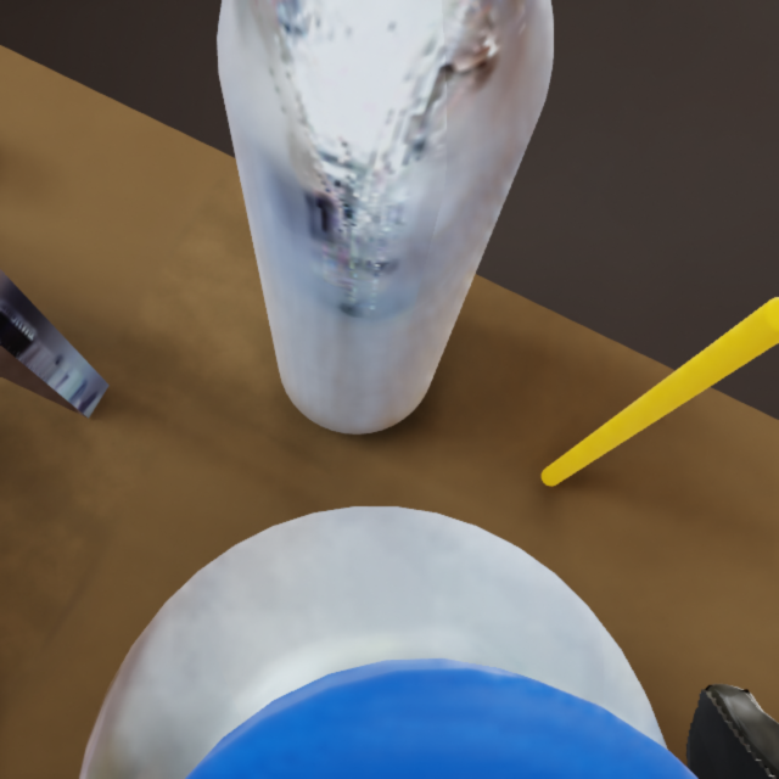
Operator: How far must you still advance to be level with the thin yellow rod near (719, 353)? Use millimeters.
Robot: 53 millimeters
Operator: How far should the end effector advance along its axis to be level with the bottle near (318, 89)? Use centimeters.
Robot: 4.4 centimeters
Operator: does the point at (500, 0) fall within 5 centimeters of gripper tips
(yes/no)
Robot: No
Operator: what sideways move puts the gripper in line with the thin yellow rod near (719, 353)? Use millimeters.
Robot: 64 millimeters to the right
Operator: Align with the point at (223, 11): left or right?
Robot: Left
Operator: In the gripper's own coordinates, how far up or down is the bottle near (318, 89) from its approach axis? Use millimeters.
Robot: 66 millimeters up
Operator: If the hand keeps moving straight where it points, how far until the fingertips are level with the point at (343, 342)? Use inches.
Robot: 3.5 inches
